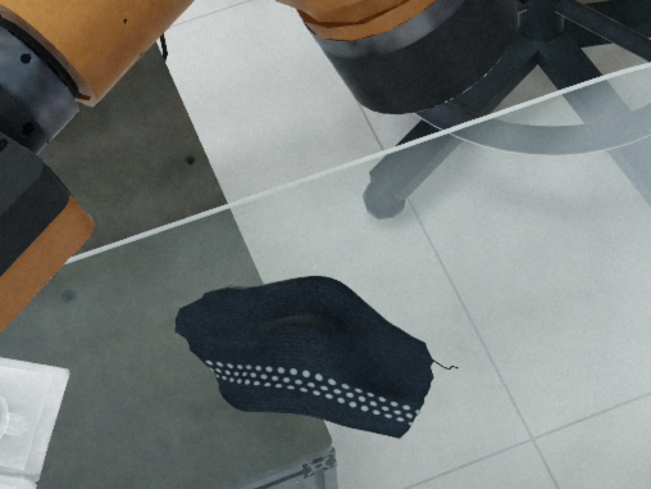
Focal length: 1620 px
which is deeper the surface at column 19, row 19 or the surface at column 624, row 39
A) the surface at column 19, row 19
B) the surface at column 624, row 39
B
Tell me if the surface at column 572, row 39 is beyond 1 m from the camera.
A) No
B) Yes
B
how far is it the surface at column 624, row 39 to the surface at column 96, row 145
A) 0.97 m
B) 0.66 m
B
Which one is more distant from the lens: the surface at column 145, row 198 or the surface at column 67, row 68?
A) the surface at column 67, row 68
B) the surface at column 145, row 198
B
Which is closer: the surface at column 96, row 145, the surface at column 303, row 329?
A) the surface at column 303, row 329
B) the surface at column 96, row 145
A
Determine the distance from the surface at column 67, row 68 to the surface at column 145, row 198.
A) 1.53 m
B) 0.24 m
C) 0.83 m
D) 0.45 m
C
